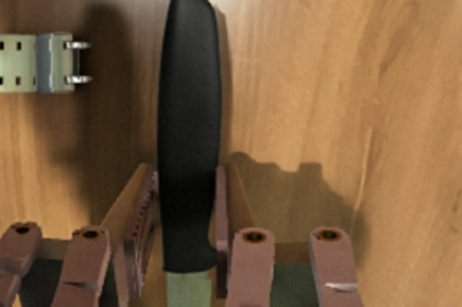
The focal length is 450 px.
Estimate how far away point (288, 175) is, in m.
0.20
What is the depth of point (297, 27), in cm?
18.5
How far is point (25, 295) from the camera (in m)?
0.10
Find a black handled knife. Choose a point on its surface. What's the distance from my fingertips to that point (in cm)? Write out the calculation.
Where the fingertips would meet: pixel (187, 190), depth ≈ 16.9 cm
Black handled knife: pixel (187, 168), depth ≈ 16.3 cm
Ahead = object depth − fingertip depth = 16.3 − 16.9 = -0.6 cm
Right of the fingertips ≈ 0.0 cm
Down from the fingertips ≈ -0.9 cm
Straight-line distance = √(ahead² + right² + down²) = √((-0.6)² + 0.0² + (-0.9)²) = 1.1 cm
